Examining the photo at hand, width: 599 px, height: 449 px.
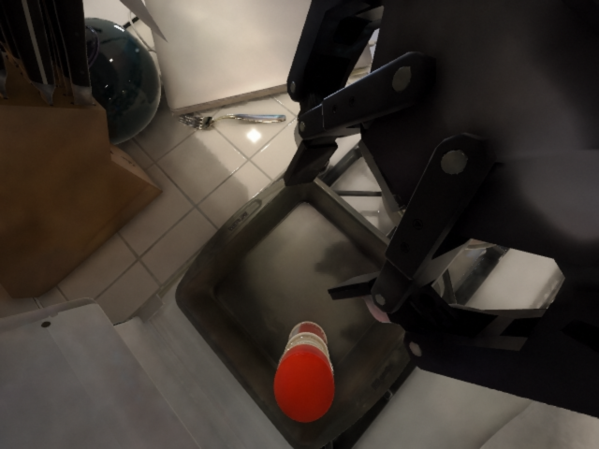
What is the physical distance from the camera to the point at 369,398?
21.0cm

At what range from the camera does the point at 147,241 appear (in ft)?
1.07

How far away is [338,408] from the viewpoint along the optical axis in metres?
0.21

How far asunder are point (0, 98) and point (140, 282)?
9.04 inches

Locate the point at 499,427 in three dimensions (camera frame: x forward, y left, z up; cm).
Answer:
(25.8, -23.8, -24.3)

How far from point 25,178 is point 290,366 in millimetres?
303

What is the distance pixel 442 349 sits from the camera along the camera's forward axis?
0.221 ft

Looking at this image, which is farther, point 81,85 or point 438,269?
point 81,85

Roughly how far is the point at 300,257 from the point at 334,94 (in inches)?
9.09

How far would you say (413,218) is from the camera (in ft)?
0.20

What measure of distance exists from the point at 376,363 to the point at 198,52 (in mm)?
520

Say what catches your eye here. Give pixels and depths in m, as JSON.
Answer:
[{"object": "metal fork", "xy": [208, 123], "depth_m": 0.371}, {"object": "kitchen knife", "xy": [22, 21], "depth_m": 0.155}, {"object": "red lid spice bottle", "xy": [303, 330], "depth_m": 0.226}]

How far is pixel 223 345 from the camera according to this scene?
0.23 meters

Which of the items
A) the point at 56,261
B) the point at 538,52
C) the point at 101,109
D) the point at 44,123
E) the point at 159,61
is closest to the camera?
the point at 538,52

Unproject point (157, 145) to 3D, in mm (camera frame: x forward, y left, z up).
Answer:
(370, 242, 135)

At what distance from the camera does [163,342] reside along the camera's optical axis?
294mm

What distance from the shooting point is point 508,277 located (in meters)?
0.30

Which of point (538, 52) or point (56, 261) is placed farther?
point (56, 261)
